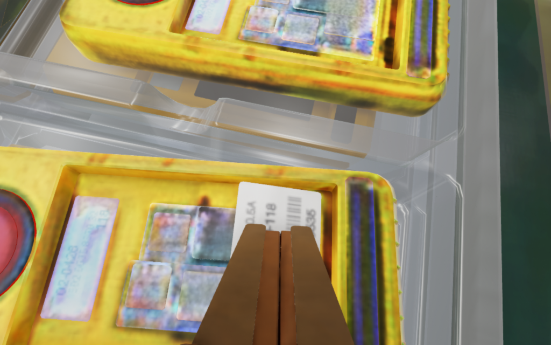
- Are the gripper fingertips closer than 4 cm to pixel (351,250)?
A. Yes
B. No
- A
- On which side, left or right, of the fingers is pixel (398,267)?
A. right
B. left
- A
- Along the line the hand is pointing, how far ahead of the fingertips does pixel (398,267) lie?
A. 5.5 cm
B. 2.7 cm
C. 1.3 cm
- C
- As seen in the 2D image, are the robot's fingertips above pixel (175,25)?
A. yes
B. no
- B
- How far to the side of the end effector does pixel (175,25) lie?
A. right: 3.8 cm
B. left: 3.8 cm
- B
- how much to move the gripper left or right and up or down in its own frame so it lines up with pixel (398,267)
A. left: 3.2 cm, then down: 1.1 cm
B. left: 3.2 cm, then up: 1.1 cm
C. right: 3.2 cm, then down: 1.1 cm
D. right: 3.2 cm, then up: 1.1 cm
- C
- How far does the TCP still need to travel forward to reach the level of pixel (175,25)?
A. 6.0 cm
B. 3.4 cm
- A
